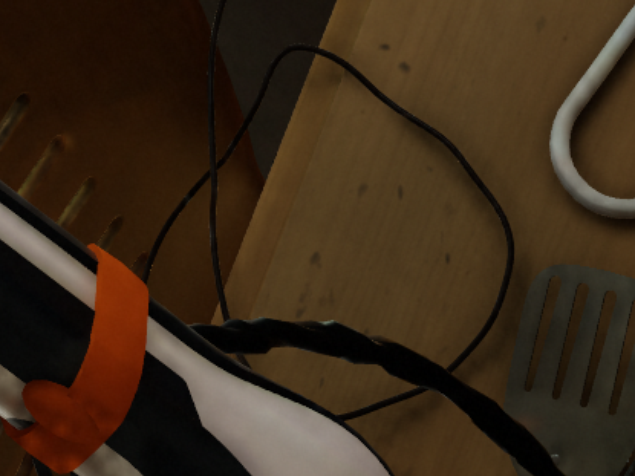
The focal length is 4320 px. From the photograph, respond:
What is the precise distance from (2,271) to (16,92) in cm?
56.8

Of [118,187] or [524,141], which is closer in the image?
[524,141]

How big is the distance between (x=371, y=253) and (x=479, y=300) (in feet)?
0.151

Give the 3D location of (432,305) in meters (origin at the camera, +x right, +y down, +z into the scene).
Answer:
(0.044, 0.026, 1.639)

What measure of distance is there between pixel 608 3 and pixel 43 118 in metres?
0.250

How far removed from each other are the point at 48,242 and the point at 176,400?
58 mm

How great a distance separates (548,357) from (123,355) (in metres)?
0.425

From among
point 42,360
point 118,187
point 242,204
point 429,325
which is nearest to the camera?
point 42,360

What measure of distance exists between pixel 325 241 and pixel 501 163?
74 mm

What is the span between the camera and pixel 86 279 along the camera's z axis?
1.223 metres

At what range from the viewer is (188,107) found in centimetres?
187.1

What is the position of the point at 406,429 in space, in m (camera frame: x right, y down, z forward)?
(0.033, 0.072, 1.621)

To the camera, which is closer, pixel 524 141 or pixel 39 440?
pixel 39 440

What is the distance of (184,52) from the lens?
1845 mm

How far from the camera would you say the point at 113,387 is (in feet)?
3.938

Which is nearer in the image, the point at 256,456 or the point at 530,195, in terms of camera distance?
the point at 256,456

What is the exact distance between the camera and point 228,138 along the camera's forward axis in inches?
75.74

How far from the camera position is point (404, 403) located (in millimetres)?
1625

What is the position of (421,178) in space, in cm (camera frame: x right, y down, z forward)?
(4.0, -2.3, 165.9)

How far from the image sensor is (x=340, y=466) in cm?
124.8

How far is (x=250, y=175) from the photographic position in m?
1.972

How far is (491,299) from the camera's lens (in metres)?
1.638

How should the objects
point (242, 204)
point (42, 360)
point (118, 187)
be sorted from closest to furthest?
point (42, 360), point (118, 187), point (242, 204)
